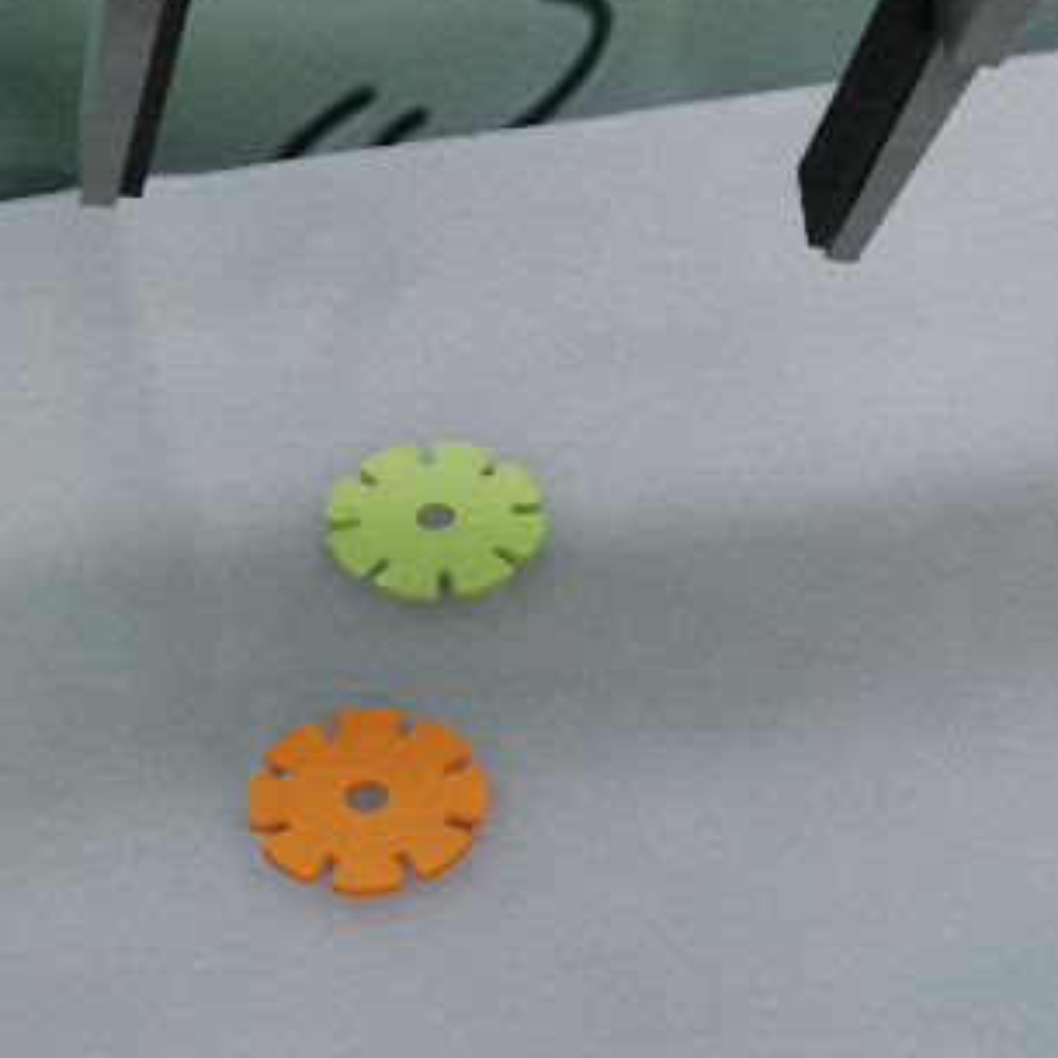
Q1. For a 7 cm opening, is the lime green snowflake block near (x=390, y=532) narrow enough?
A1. yep

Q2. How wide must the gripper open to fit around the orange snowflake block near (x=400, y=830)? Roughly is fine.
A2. about 3 cm

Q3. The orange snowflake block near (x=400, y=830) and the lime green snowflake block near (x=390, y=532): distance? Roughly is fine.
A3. about 6 cm

